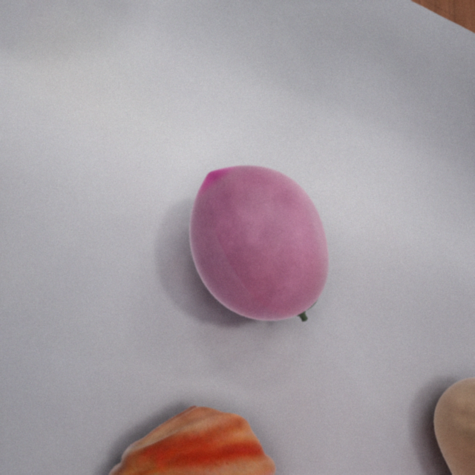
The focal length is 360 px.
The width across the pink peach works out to 2.1 in.
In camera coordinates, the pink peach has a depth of 4.8 in.
